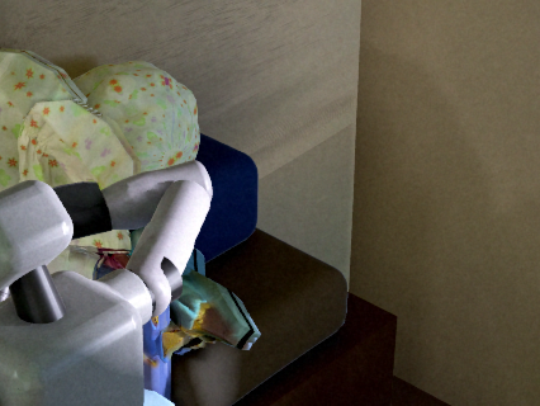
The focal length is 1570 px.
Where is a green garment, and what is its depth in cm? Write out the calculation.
Location: (216, 312)
Endpoints: (203, 341), (229, 289)
Span in pixels = √((229 - 203)² + (341 - 289)²) = 58 px
Real span ≈ 11.4 cm
Depth = focal length · real span / span in pixels = 1570 · 11.4 / 58 = 308.6 cm
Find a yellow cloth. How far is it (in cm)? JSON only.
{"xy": [175, 338], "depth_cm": 296.1}
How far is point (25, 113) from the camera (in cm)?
293.0
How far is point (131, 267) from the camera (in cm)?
255.1
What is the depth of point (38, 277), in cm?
234.2
